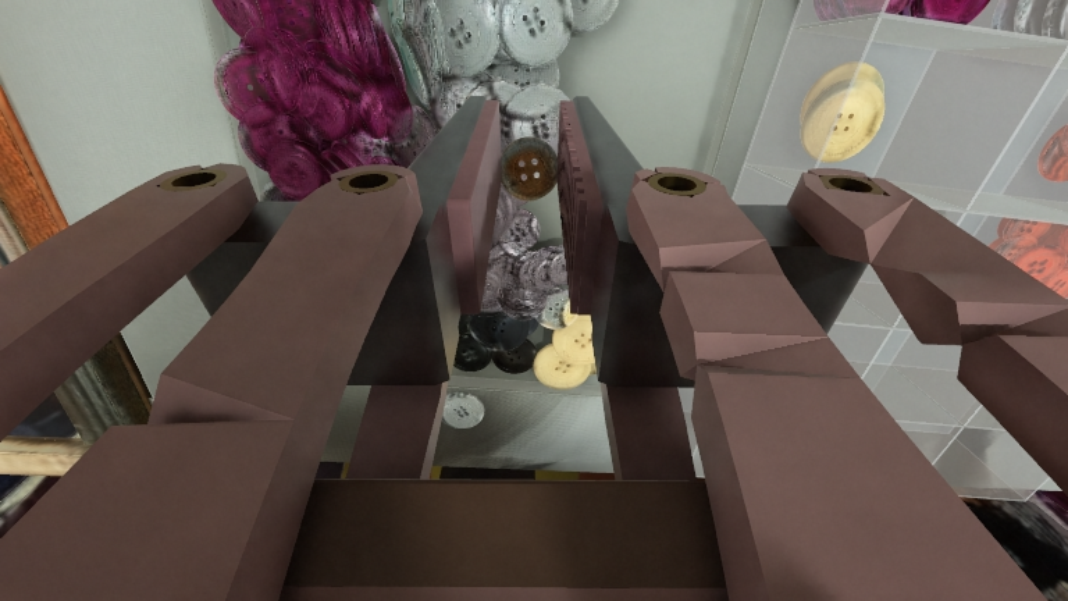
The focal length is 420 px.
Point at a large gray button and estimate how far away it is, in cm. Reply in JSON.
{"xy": [462, 416], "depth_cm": 24.1}
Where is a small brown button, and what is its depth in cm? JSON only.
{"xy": [547, 174], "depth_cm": 11.0}
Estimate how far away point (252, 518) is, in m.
0.02
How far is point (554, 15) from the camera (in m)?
0.14
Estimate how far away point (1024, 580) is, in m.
0.01
